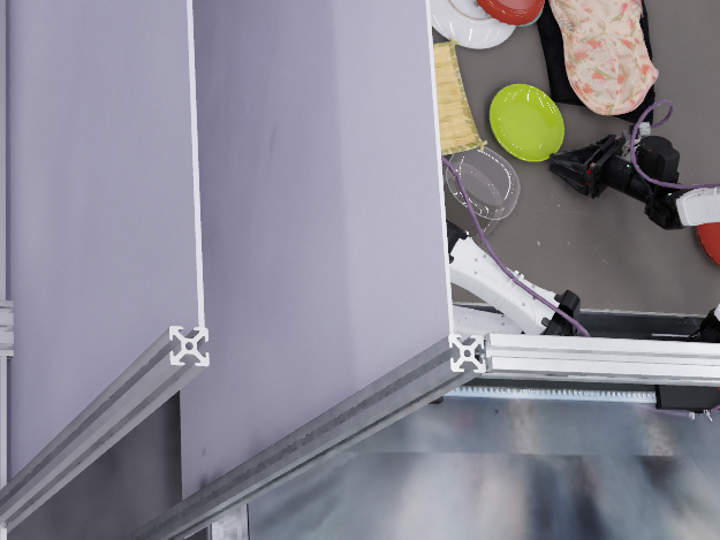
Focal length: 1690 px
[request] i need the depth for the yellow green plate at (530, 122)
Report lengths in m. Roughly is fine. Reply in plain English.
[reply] Close to 3.1m.
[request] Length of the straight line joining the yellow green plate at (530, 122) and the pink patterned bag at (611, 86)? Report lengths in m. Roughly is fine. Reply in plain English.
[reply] Straight line: 0.2m.
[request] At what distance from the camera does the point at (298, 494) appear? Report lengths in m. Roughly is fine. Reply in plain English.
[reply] Around 2.7m.
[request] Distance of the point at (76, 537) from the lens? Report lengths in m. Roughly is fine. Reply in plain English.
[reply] Its depth is about 3.3m.
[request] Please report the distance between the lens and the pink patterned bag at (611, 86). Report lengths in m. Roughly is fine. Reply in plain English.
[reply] 3.1m, roughly.
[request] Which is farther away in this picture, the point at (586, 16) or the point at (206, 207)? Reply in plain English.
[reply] I'd go with the point at (586, 16).
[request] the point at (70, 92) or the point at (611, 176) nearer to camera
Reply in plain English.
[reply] I'd say the point at (70, 92).
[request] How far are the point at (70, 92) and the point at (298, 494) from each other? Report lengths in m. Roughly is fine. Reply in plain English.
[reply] Best guess: 0.8m.
